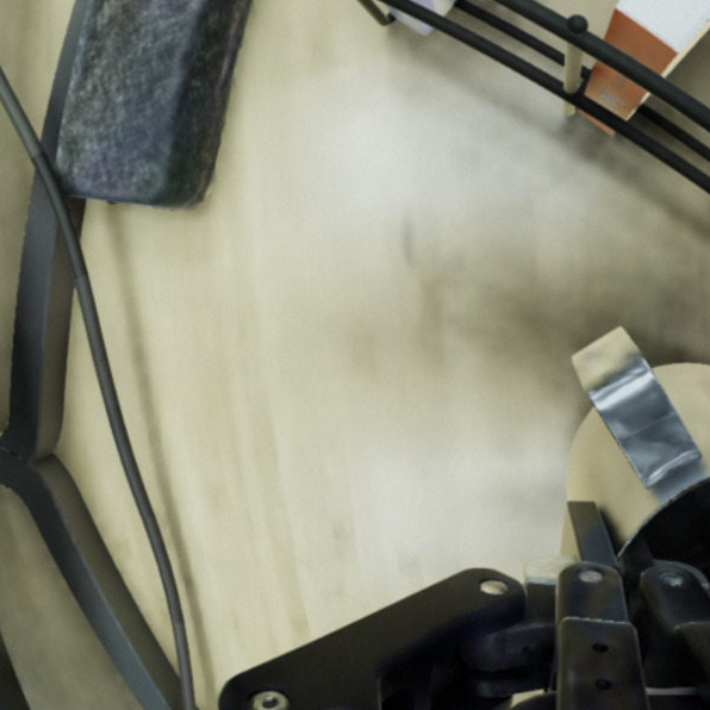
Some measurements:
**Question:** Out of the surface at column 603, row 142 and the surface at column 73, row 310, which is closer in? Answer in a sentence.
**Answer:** In the comparison between the surface at column 603, row 142 and the surface at column 73, row 310, the closer to the camera is the surface at column 603, row 142.

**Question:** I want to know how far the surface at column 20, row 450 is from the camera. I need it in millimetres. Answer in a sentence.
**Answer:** From where the picture was taken, the surface at column 20, row 450 is about 257 mm away.

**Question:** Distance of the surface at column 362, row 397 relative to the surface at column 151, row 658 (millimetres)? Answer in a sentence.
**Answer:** The vector from the surface at column 151, row 658 to the surface at column 362, row 397 has a length of 149 mm.

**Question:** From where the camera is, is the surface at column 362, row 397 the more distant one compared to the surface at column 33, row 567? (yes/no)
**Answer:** No.

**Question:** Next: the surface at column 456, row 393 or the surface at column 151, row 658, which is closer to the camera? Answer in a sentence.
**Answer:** In the comparison between the surface at column 456, row 393 and the surface at column 151, row 658, the closer to the camera is the surface at column 456, row 393.

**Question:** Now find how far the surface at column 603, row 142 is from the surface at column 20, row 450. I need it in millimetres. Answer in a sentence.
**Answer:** Going straight from the surface at column 20, row 450 to the surface at column 603, row 142 covers 243 mm.

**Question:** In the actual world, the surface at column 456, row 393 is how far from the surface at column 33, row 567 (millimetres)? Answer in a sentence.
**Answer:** The distance from the surface at column 456, row 393 to the surface at column 33, row 567 is 212 mm.

